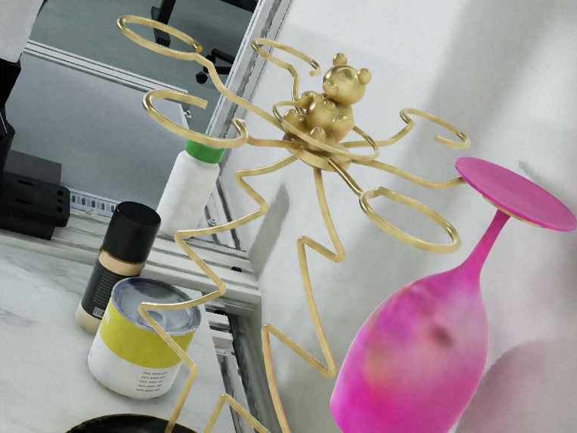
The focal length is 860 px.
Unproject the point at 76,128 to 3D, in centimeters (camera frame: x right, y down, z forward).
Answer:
(-27.0, -11.2, 109.2)

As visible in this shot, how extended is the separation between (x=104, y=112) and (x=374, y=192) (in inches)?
32.79

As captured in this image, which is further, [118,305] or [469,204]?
[118,305]

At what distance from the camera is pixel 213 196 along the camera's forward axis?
1.082 meters

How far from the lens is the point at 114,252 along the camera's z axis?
27.50 inches

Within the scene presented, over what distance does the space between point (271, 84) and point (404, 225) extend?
1.444 ft

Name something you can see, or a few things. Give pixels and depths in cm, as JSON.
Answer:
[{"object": "white bottle", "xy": [190, 195], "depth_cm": 92.0}, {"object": "pink wine glass", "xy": [427, 363], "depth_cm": 46.8}, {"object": "gold stand", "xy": [334, 113], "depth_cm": 45.3}]

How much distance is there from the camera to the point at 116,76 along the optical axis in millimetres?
1324

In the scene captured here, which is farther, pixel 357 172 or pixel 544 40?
pixel 357 172

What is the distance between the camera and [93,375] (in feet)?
2.233

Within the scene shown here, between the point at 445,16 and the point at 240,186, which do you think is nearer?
the point at 240,186

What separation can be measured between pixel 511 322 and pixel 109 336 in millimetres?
312

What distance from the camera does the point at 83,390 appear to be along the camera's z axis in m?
0.665

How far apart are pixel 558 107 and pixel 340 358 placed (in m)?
0.287

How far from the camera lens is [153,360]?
0.663m

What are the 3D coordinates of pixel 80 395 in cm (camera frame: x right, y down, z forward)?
(-16.0, 13.7, 65.8)

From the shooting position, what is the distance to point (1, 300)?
2.371 ft

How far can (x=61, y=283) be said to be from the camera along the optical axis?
77.9cm
